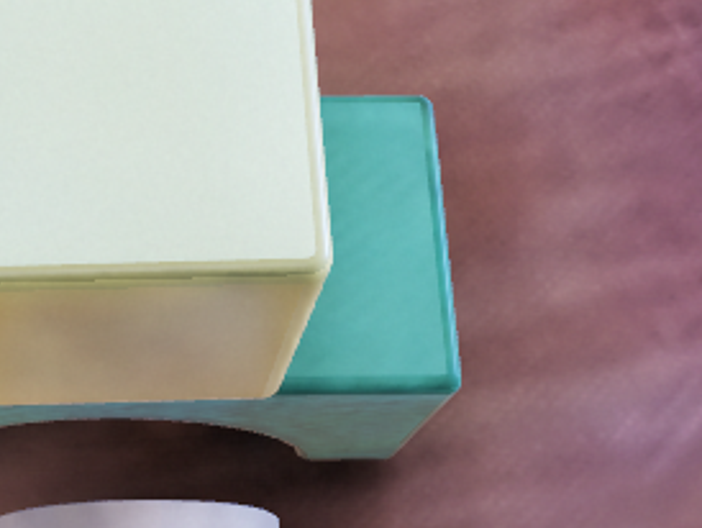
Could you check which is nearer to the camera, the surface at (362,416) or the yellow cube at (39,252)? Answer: yellow cube at (39,252)
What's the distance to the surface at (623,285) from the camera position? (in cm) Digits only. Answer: 13.2
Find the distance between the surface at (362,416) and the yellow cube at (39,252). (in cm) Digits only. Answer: 4.6
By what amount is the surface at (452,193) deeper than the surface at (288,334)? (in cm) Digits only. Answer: 6.3
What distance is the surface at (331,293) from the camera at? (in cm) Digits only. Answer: 9.2
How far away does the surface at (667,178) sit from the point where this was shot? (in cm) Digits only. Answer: 13.9
